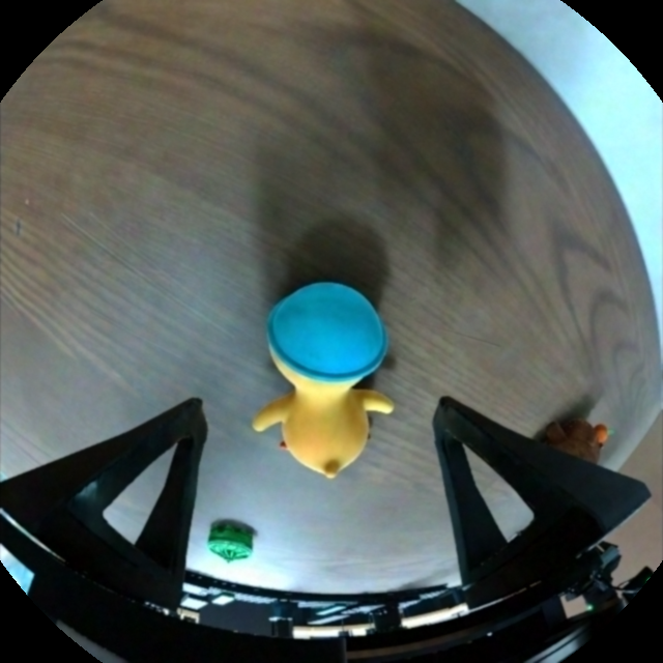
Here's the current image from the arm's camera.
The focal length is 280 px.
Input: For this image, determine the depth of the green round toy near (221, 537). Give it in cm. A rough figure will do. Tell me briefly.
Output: Approximately 21 cm.
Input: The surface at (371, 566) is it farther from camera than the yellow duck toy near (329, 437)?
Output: yes
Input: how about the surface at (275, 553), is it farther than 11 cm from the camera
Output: yes
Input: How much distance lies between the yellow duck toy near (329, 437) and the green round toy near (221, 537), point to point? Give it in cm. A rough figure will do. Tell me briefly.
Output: My estimate is 21 cm.
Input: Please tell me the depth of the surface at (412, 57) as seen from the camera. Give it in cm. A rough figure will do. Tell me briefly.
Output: It's about 9 cm away.
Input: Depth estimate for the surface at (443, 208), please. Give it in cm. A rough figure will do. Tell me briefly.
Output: Roughly 13 cm.
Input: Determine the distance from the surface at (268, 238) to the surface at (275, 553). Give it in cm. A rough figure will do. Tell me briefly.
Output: approx 35 cm
